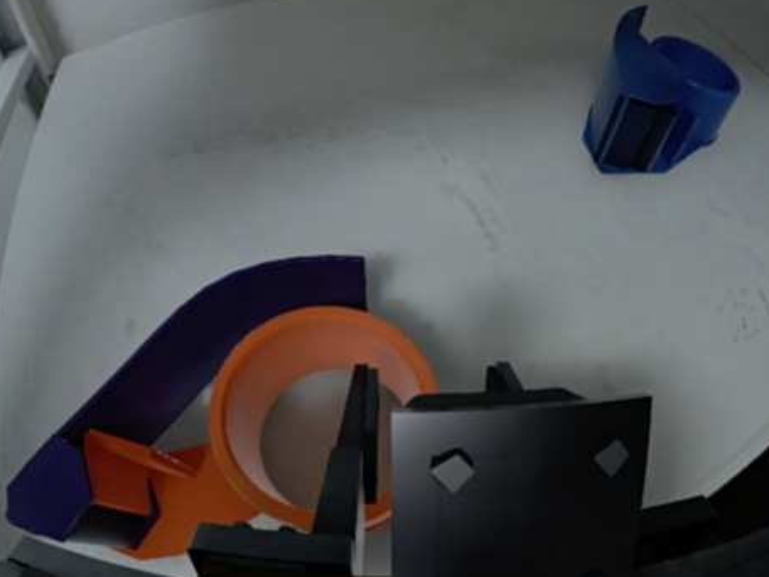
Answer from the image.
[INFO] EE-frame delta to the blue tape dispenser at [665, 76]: 151 millimetres to the right; 108 millimetres up; 133 millimetres forward.
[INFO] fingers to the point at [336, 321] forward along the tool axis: 23 millimetres.
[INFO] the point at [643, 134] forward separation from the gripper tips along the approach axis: 126 millimetres.
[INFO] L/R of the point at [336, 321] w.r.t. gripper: Left.
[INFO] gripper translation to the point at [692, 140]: 204 millimetres to the right; 70 millimetres up; 173 millimetres forward.
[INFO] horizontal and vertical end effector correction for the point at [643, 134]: 133 millimetres to the right; 72 millimetres up.
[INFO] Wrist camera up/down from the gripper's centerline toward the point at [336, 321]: Up.
